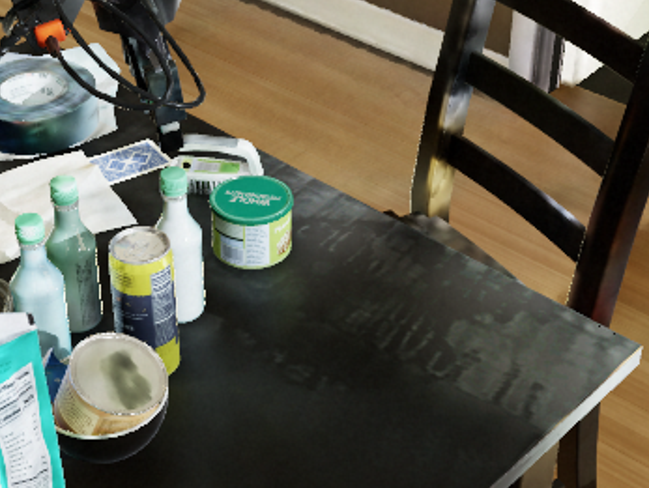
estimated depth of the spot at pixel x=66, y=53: 1.74 metres
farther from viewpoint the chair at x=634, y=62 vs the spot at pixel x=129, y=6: the chair at x=634, y=62
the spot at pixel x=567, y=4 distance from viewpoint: 1.71 metres
